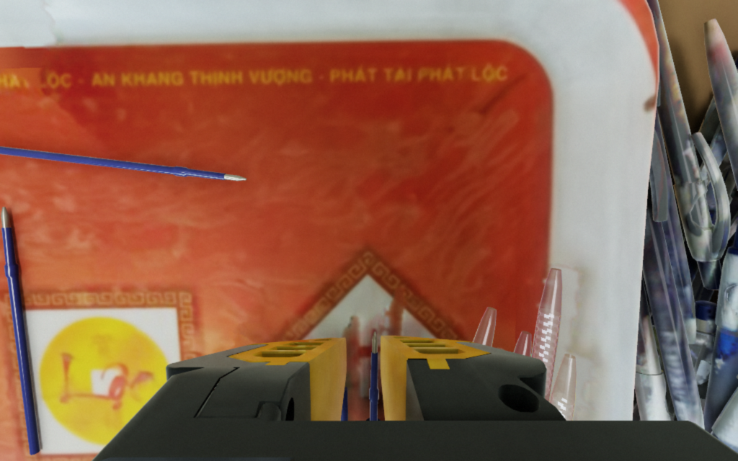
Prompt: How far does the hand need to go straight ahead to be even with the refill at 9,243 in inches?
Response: 0.5

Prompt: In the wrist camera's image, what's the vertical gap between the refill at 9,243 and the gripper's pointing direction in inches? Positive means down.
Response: -1.6

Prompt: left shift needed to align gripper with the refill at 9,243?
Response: Yep.

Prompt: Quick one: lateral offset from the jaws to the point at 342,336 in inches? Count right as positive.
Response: -0.4

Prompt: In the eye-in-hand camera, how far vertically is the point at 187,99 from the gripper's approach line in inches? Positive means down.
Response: -3.9

